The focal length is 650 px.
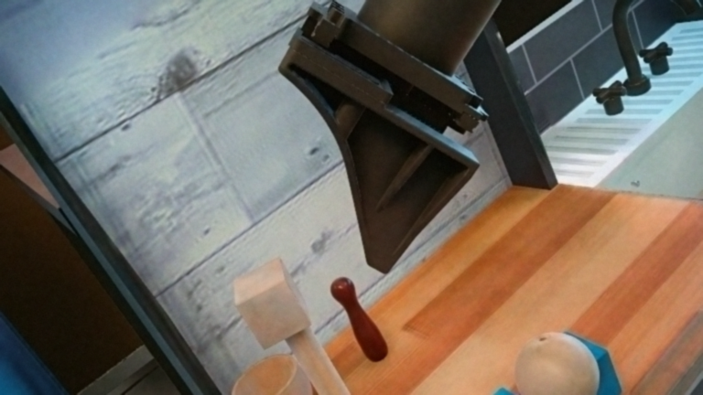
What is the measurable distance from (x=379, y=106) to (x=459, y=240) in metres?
0.307

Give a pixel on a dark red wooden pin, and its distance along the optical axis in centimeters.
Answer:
(360, 324), 46.1 centimeters

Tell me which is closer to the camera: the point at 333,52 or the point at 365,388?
the point at 333,52

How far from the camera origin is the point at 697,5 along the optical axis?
1.869ft

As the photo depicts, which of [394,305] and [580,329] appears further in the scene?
[394,305]

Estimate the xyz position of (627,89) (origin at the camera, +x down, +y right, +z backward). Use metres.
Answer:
(-0.110, 0.281, -0.663)

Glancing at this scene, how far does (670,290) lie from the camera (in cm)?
40.9

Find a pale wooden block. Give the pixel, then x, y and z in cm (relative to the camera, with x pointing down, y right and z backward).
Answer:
(270, 292), at (4.7, -4.0, -32.1)

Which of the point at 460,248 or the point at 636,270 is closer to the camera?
the point at 636,270

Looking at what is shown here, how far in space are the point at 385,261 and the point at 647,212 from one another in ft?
0.840

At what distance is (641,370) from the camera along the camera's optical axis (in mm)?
366

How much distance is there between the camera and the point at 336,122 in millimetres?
294

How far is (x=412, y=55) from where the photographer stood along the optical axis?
0.303 m

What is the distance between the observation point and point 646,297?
0.413 m

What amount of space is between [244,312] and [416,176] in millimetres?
108

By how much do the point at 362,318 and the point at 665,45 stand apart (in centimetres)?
45.7

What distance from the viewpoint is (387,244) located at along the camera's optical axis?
13.02 inches

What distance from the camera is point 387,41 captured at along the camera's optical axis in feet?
0.968

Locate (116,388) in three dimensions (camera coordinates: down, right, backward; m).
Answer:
(0.515, -0.634, -1.760)
